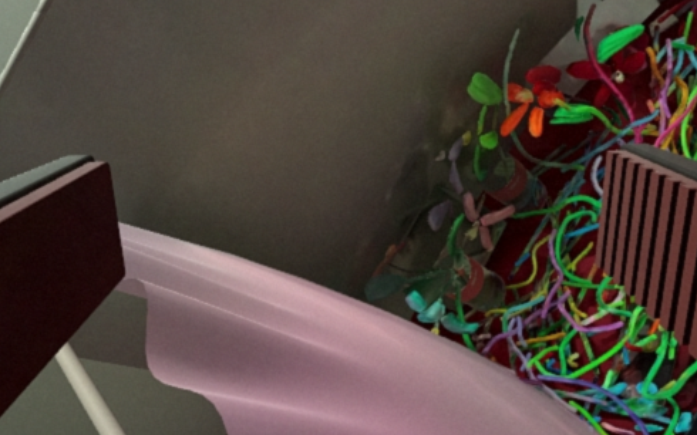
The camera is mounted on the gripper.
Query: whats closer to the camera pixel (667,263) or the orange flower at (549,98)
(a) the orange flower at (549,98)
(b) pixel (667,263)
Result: (b) pixel (667,263)
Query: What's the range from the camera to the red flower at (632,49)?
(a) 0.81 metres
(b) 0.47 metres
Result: (a) 0.81 metres
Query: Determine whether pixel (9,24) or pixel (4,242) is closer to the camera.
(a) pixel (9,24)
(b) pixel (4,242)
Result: (b) pixel (4,242)
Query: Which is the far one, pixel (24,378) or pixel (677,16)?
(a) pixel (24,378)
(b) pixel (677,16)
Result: (b) pixel (677,16)
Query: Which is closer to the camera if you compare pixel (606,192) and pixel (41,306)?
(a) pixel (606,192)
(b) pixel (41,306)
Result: (b) pixel (41,306)
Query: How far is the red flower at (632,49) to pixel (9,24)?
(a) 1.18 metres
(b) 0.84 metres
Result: (a) 1.18 metres
